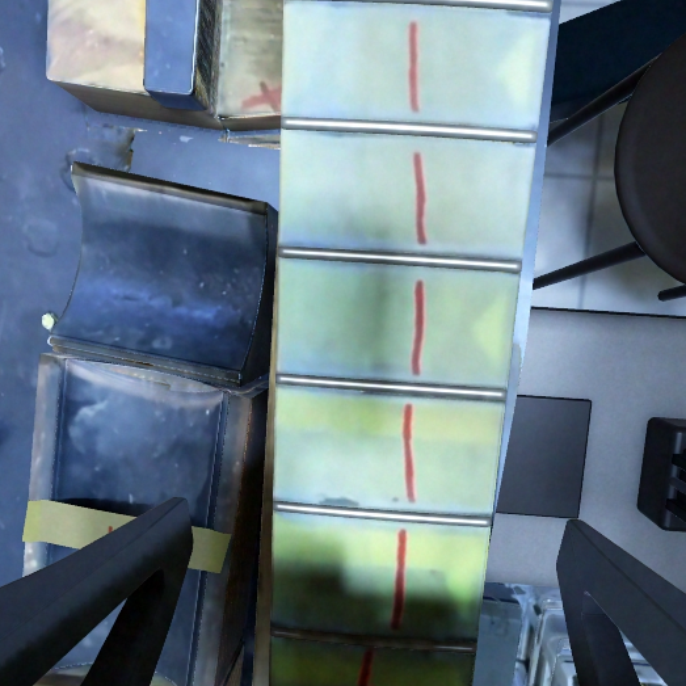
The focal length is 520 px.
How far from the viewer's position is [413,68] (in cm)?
10.0

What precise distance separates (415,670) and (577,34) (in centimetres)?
89.6

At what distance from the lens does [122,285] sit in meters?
0.175

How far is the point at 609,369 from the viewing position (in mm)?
808

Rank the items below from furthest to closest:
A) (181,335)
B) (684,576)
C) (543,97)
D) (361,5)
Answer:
(684,576)
(543,97)
(181,335)
(361,5)

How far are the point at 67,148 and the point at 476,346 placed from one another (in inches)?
7.22

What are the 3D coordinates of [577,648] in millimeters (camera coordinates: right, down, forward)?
(45, 59, 95)

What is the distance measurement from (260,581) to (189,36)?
172 millimetres

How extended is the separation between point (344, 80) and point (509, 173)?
36mm

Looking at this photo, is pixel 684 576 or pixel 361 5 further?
pixel 684 576

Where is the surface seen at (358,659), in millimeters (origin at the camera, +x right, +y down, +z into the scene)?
(4, 69, 111)

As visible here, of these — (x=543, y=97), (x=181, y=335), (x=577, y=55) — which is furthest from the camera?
(x=577, y=55)

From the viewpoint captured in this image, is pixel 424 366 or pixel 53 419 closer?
pixel 424 366

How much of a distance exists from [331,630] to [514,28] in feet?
0.414

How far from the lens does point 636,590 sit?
76mm

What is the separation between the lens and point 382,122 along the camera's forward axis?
100mm

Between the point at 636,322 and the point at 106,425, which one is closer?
the point at 106,425

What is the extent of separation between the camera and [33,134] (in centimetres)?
21.0

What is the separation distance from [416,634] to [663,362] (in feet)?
2.782

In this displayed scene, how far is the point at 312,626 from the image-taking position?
0.111 metres

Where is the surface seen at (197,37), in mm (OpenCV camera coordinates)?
(-44, -93, 168)

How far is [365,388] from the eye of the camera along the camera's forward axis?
0.345ft

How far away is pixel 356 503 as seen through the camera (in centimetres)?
10.8
